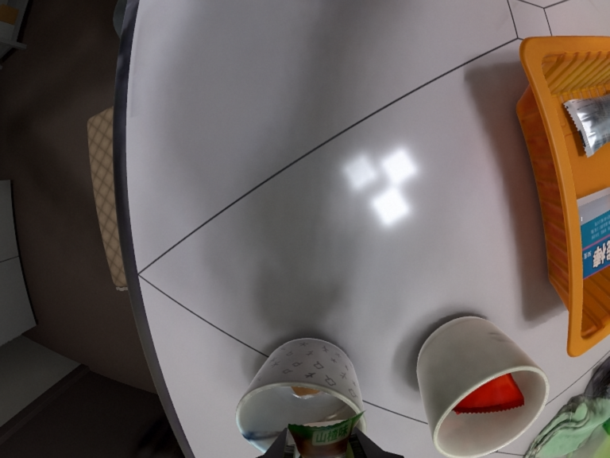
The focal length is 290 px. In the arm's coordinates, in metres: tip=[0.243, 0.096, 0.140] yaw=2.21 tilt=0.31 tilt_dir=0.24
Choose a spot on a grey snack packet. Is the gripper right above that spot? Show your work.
Grey snack packet: at (591, 129)
Where the gripper would land: (331, 317)
Error right in the image: about 0.209 m
Error up in the image: about 0.152 m
Image right, in the arm's axes = (cos(yaw), sin(yaw)) = (cos(2.21), sin(2.21)) = (-0.597, 0.803)
Image up, in the arm's axes = (-sin(yaw), cos(yaw)) = (-0.803, -0.597)
Move = error right * image right + error up * image up = 0.209 * (-0.597, 0.803) + 0.152 * (-0.803, -0.597) = (-0.247, 0.077) m
Goal = tip + move = (0.243, 0.096) + (-0.247, 0.077) = (-0.004, 0.173) m
Length of the move = sqrt((-0.247)^2 + 0.077^2) = 0.259 m
Lined up (within 0.02 m)? 0.259 >= 0.02, so no
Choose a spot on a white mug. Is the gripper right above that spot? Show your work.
White mug: at (484, 346)
Where the gripper would land: (331, 317)
Error right in the image: about 0.095 m
Error up in the image: about 0.007 m (as if seen from straight overhead; perspective puts the point's pixel below the landing spot)
Image right, in the arm's axes = (cos(yaw), sin(yaw)) = (cos(2.21), sin(2.21)) = (-0.597, 0.803)
Image up, in the arm's axes = (-sin(yaw), cos(yaw)) = (-0.803, -0.597)
Move = error right * image right + error up * image up = 0.095 * (-0.597, 0.803) + 0.007 * (-0.803, -0.597) = (-0.062, 0.072) m
Goal = tip + move = (0.243, 0.096) + (-0.062, 0.072) = (0.181, 0.168) m
Length of the move = sqrt((-0.062)^2 + 0.072^2) = 0.095 m
Lined up (within 0.02 m)? 0.095 >= 0.02, so no
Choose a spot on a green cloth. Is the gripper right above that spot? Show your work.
Green cloth: at (552, 436)
Where the gripper would land: (331, 317)
Error right in the image: about 0.275 m
Error up in the image: about -0.173 m
Image right, in the arm's axes = (cos(yaw), sin(yaw)) = (cos(2.21), sin(2.21)) = (-0.597, 0.803)
Image up, in the arm's axes = (-sin(yaw), cos(yaw)) = (-0.803, -0.597)
Move = error right * image right + error up * image up = 0.275 * (-0.597, 0.803) + (-0.173) * (-0.803, -0.597) = (-0.025, 0.324) m
Goal = tip + move = (0.243, 0.096) + (-0.025, 0.324) = (0.218, 0.420) m
Length of the move = sqrt((-0.025)^2 + 0.324^2) = 0.325 m
Lined up (within 0.02 m)? 0.325 >= 0.02, so no
